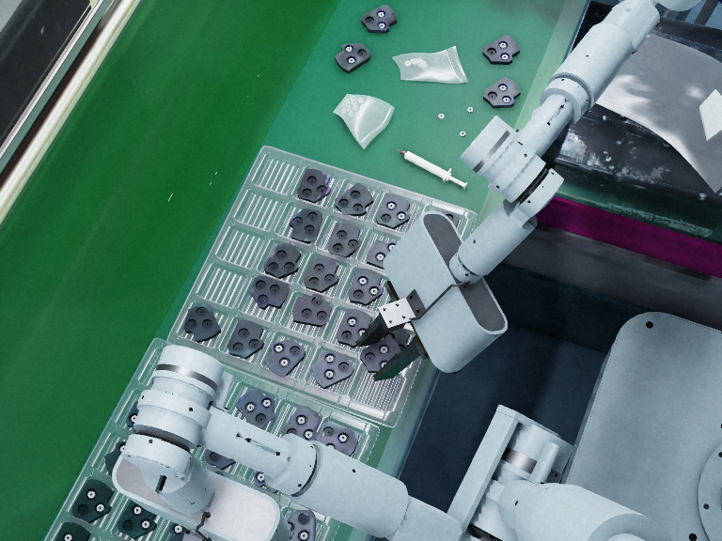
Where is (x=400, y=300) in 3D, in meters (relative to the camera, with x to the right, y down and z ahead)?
(0.044, 0.032, 1.105)

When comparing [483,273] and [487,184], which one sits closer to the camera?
[483,273]

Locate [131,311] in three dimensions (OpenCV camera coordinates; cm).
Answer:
(-29.3, 5.2, 128.3)

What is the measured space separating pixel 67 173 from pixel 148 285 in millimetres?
212

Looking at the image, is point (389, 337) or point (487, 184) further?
point (487, 184)

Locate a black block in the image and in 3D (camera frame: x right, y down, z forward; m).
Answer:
(196, 318), at (-0.206, 0.061, 1.260)

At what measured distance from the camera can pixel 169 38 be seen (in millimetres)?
1459

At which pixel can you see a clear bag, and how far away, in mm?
(423, 62), 1404 mm

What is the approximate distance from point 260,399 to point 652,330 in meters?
0.764

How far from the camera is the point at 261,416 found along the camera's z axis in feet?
3.962

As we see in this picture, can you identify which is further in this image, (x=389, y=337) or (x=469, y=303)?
(x=389, y=337)

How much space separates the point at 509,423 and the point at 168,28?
2.752ft

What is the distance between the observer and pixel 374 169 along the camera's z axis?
4.424 ft

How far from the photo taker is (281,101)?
4.606ft

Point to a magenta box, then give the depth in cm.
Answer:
[564, 210], 156.9 cm

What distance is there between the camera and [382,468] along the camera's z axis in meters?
1.181

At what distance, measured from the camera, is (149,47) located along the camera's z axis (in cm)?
145.4

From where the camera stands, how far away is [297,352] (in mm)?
1239

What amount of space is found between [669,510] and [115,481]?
3.179 feet

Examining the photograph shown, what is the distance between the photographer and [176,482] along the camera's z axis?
0.796m
